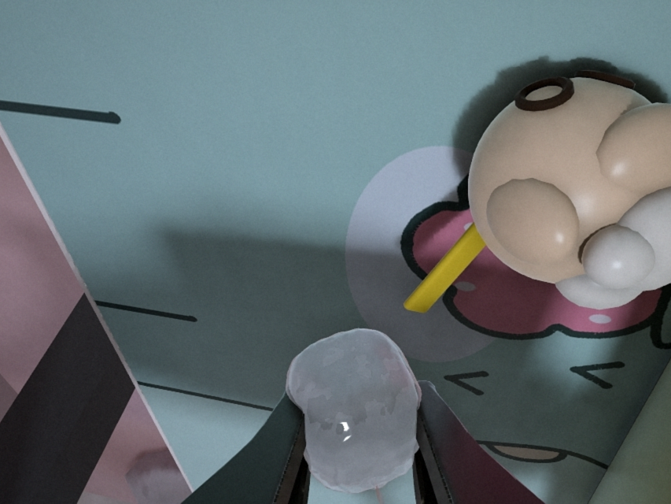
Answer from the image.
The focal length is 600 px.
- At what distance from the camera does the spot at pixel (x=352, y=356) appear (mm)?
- 134 mm.
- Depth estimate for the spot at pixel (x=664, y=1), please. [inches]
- 3.5 in.
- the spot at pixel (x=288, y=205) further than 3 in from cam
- Yes.
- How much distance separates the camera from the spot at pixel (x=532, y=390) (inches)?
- 7.0 in.
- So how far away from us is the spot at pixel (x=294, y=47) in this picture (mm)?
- 111 mm.
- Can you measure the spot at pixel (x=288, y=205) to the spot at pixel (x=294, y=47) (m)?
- 0.041 m.
